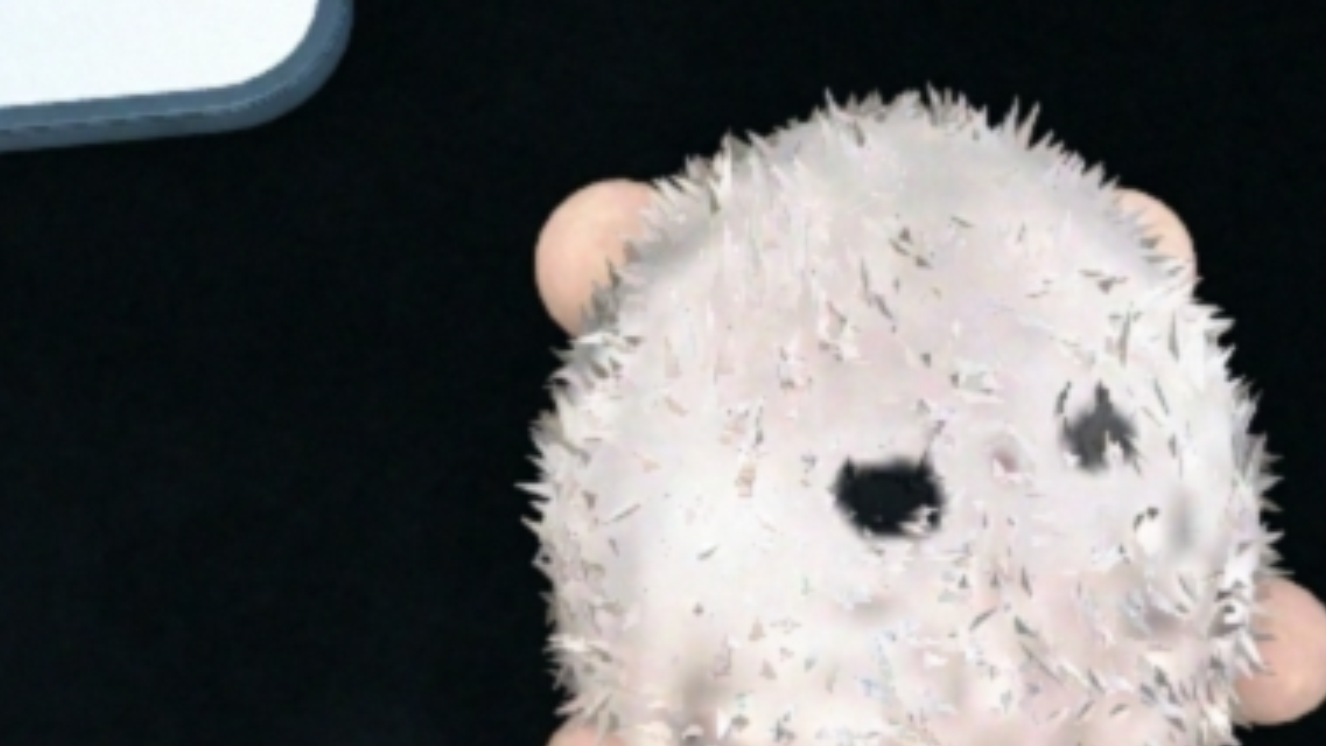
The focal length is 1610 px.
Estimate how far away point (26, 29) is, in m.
0.179
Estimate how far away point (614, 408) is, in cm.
14.1
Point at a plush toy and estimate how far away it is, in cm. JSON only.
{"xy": [928, 572], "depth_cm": 13.4}
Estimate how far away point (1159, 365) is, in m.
0.145
